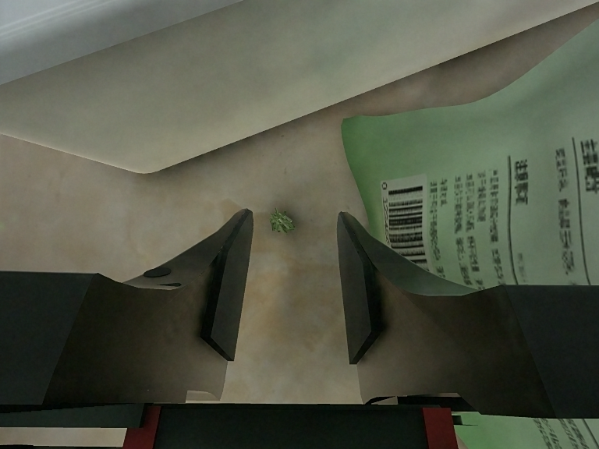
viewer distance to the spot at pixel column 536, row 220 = 11.9 centimetres
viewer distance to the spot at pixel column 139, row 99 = 10.5 centimetres
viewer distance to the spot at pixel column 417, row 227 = 15.4 centimetres
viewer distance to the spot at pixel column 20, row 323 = 3.3 centimetres
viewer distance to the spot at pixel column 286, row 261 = 19.2 centimetres
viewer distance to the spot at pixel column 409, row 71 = 18.8 centimetres
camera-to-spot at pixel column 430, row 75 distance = 20.7 centimetres
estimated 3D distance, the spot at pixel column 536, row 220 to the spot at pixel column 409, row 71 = 11.6 centimetres
